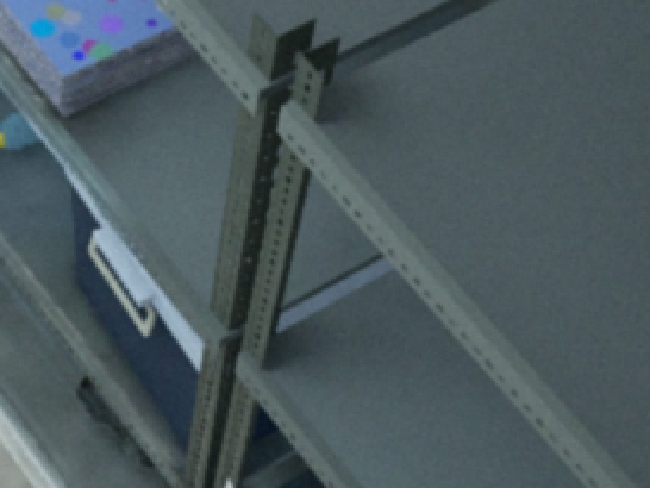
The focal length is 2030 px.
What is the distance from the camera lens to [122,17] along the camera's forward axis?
8.616ft

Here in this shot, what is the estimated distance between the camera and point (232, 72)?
210.4cm

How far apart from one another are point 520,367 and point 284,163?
38.6cm

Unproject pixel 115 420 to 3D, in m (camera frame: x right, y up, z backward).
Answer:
(-0.339, -0.285, -3.289)

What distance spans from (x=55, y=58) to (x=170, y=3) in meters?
0.455

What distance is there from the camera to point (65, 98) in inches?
102.06

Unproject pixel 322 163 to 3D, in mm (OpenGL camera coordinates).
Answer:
(-2, 82, -2044)

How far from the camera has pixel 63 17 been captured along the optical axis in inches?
102.88

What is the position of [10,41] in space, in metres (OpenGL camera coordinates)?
(-0.412, 0.265, -2.644)

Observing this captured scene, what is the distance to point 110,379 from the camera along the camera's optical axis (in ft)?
9.472

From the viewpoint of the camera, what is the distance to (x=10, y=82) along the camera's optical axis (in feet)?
8.685

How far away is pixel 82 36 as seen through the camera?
2598 millimetres

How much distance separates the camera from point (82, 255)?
9.480 feet

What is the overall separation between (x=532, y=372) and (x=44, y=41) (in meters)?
0.952

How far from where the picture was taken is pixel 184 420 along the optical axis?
9.118 ft
